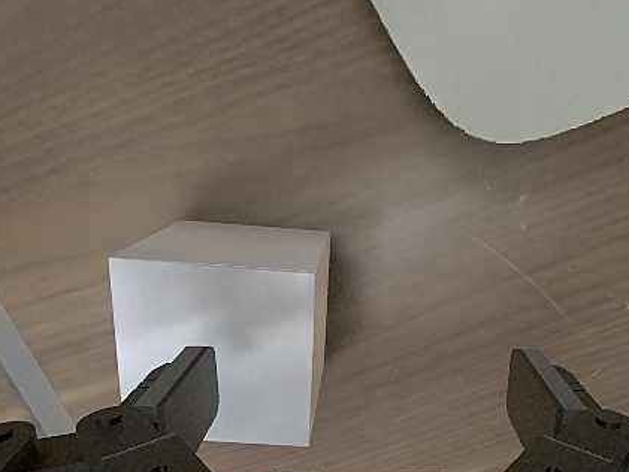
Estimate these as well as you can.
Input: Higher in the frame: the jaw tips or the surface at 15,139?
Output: The surface at 15,139
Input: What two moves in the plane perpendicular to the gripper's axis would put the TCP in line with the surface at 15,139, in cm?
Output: Left 14 cm and up 7 cm
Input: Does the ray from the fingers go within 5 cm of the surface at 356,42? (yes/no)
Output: No
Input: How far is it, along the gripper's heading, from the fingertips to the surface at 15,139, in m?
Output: 0.08 m
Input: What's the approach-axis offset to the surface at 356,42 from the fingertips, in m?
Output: 0.08 m
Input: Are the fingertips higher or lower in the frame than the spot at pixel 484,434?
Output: Higher
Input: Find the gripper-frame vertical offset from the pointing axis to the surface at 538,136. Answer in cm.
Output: Up 7 cm
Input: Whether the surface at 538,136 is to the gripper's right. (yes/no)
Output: Yes
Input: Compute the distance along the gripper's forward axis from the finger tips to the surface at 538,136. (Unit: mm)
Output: 56 mm
